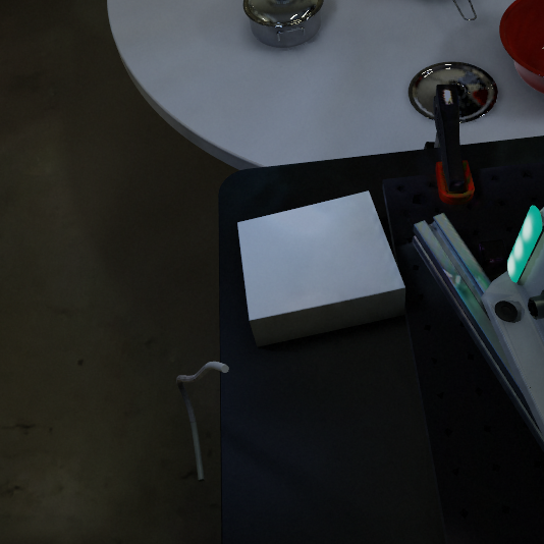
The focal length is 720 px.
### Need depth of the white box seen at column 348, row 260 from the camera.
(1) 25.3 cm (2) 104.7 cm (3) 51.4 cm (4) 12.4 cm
(3) 51.4 cm

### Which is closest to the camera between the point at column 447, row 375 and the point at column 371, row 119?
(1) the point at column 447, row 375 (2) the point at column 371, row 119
(1) the point at column 447, row 375

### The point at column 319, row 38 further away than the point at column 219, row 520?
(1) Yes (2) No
(2) No

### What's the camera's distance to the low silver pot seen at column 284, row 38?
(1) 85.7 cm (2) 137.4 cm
(1) 85.7 cm

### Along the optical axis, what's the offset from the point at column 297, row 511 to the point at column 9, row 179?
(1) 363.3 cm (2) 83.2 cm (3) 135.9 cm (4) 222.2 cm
(3) 135.9 cm

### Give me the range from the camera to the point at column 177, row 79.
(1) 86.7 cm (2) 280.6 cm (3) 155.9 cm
(1) 86.7 cm

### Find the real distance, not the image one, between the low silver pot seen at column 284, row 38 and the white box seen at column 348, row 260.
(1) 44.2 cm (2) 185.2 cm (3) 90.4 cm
(1) 44.2 cm

